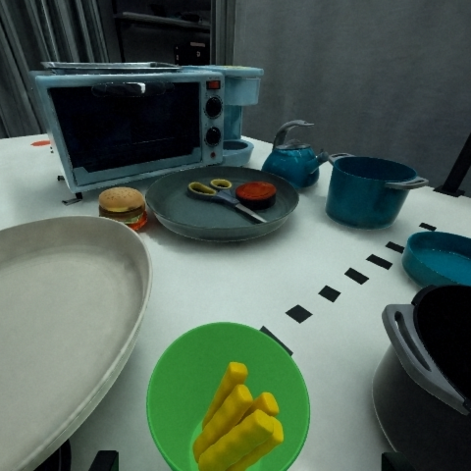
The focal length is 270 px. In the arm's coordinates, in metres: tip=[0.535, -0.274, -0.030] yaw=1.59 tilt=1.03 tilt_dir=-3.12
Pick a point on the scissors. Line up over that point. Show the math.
Scissors: pixel (223, 197)
Spot straight below the gripper: below the image
Gap right in the image ~ 0.002 m
Gap up in the image ~ 0.385 m
Image right, in the arm's axes = (cos(yaw), sin(yaw)) = (cos(1.59), sin(1.59)) = (-0.019, 1.000)
Image up, in the arm's axes = (-sin(yaw), cos(yaw)) = (-1.000, -0.019)
Move = gap right * image right + gap up * image up = 0.002 * (-0.019, 1.000) + 0.385 * (-1.000, -0.019) = (-0.385, -0.005) m
Goal = tip + move = (0.535, -0.274) + (-0.385, -0.005) = (0.150, -0.279) m
Length of the move = sqrt((-0.385)**2 + (-0.005)**2) = 0.385 m
Lined up already (within 0.02 m)? 0.385 >= 0.02, so no
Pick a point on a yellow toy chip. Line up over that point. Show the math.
Yellow toy chip: pixel (247, 436)
Spot straight below the gripper: below the image
Gap right in the image ~ 0.005 m
Gap up in the image ~ 0.017 m
Image right, in the arm's axes = (cos(yaw), sin(yaw)) = (cos(1.59), sin(1.59)) = (-0.019, 1.000)
Image up, in the arm's axes = (-sin(yaw), cos(yaw)) = (-1.000, -0.019)
Move = gap right * image right + gap up * image up = 0.005 * (-0.019, 1.000) + 0.017 * (-1.000, -0.019) = (-0.017, 0.005) m
Goal = tip + move = (0.535, -0.274) + (-0.017, 0.005) = (0.518, -0.269) m
Length of the move = sqrt((-0.017)**2 + 0.005**2) = 0.018 m
Lined up already (within 0.02 m)? 0.018 < 0.02, so yes
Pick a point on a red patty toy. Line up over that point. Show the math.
Red patty toy: pixel (250, 193)
Spot straight below the gripper: below the image
Gap right in the image ~ 0.049 m
Gap up in the image ~ 0.379 m
Image right, in the arm's axes = (cos(yaw), sin(yaw)) = (cos(1.59), sin(1.59)) = (-0.019, 1.000)
Image up, in the arm's axes = (-sin(yaw), cos(yaw)) = (-1.000, -0.019)
Move = gap right * image right + gap up * image up = 0.049 * (-0.019, 1.000) + 0.379 * (-1.000, -0.019) = (-0.380, 0.042) m
Goal = tip + move = (0.535, -0.274) + (-0.380, 0.042) = (0.155, -0.232) m
Length of the move = sqrt((-0.380)**2 + 0.042**2) = 0.382 m
Lined up already (within 0.02 m)? 0.382 >= 0.02, so no
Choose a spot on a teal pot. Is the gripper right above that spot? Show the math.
Teal pot: pixel (369, 201)
Spot straight below the gripper: below the image
Gap right in the image ~ 0.207 m
Gap up in the image ~ 0.301 m
Image right, in the arm's axes = (cos(yaw), sin(yaw)) = (cos(1.59), sin(1.59)) = (-0.019, 1.000)
Image up, in the arm's axes = (-sin(yaw), cos(yaw)) = (-1.000, -0.019)
Move = gap right * image right + gap up * image up = 0.207 * (-0.019, 1.000) + 0.301 * (-1.000, -0.019) = (-0.305, 0.201) m
Goal = tip + move = (0.535, -0.274) + (-0.305, 0.201) = (0.230, -0.073) m
Length of the move = sqrt((-0.305)**2 + 0.201**2) = 0.365 m
Lined up (within 0.02 m)? 0.365 >= 0.02, so no
